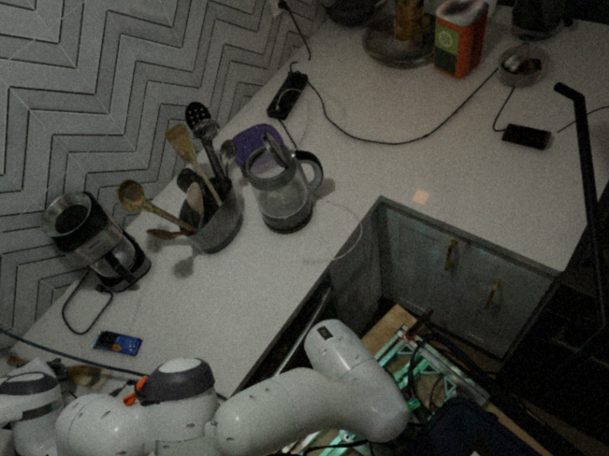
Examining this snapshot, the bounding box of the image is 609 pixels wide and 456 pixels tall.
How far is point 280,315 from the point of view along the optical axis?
3.873 ft

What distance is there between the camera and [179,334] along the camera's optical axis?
120.1 cm

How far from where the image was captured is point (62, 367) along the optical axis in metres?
1.10

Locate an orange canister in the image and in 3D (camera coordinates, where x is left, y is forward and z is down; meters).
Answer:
[467,39], at (-0.495, 1.405, -0.574)

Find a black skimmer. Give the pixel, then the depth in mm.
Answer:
[213, 158], 1259 mm

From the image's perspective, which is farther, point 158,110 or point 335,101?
point 335,101

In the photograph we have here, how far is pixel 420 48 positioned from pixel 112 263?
4.177ft

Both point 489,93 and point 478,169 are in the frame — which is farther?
point 489,93

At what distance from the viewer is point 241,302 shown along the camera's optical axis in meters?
1.22

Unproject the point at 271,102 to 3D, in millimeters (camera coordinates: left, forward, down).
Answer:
(115, 1580, -438)

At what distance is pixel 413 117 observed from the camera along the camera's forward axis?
1477 mm

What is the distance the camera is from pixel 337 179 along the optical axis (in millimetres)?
1393

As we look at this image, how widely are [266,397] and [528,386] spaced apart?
1.33 m

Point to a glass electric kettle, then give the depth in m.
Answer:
[278, 198], 1.185 m

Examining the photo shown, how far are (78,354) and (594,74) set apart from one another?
1.75 m

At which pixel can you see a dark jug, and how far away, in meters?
(542,3), 1.454 meters

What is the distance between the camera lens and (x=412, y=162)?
138.0 centimetres

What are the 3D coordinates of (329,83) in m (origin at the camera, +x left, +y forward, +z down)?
(-0.090, 1.636, -0.518)

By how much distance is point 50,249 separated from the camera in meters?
1.24

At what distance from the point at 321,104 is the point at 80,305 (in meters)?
1.01

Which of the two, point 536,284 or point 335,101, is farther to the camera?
point 335,101
